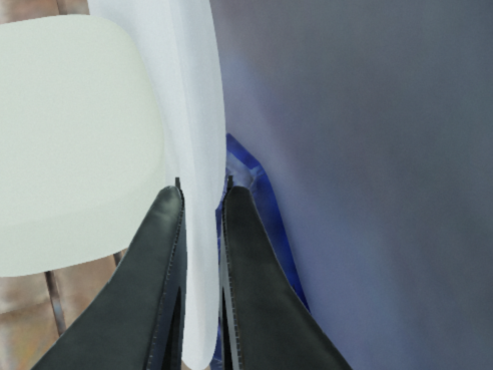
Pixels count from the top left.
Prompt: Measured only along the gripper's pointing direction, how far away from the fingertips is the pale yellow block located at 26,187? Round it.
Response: 3 cm

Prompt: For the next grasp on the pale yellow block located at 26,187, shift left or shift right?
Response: left

